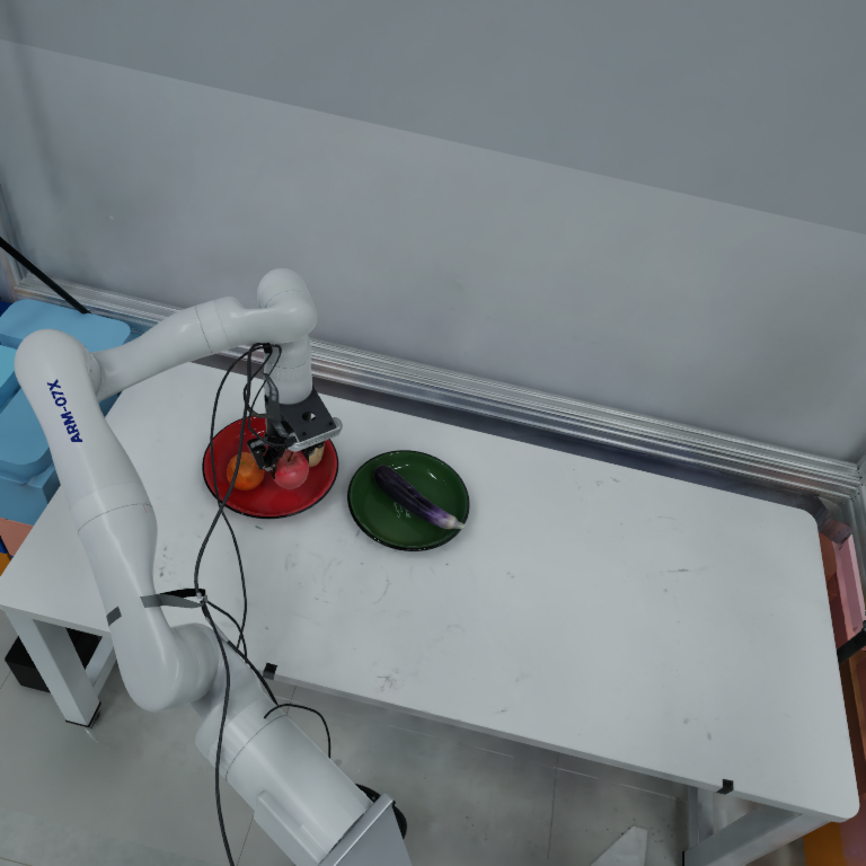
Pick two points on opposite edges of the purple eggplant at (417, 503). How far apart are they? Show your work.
Real span ~ 17.9 cm
Opposite edges: (374, 470), (450, 528)
Apparent span = sqrt((450 - 374)**2 + (528 - 470)**2) = 96 px
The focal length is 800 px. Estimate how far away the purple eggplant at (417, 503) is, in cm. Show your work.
Depth = focal length * real span / apparent span = 800 * 17.9 / 96 = 149.2 cm
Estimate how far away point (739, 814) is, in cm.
172.8
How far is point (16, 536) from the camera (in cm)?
166.0
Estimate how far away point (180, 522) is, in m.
1.39
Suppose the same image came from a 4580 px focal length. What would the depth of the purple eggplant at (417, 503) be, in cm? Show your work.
Depth = focal length * real span / apparent span = 4580 * 17.9 / 96 = 854.0 cm
